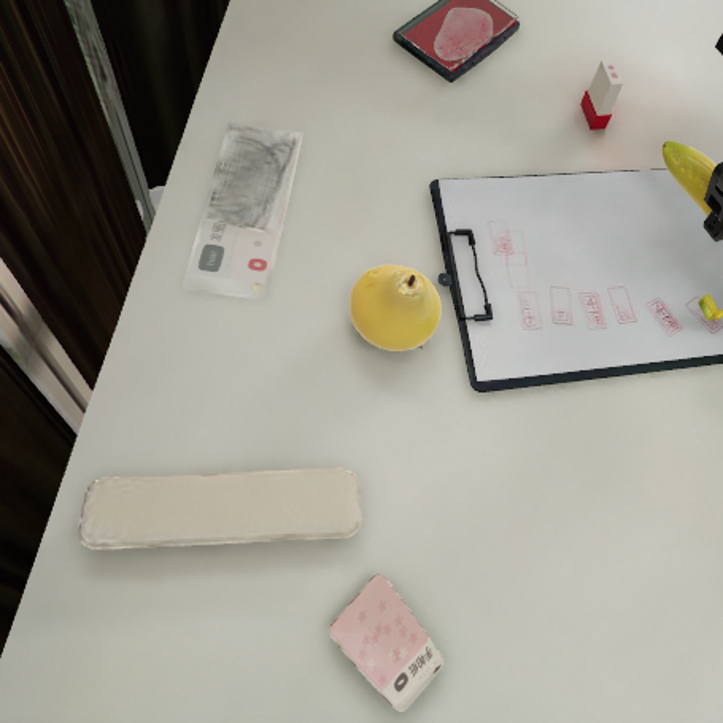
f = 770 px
The span of the pink tissue pack near 377,607 from edge to edge is 2 in.
A gripper closing on the yellow pear near 401,299 needs an opening of about 3 in.
Of the stamp and the yellow pear near 401,299, the more remote from the camera is the stamp.
The camera's distance to the pink tissue pack near 377,607 comes out to 21 in.
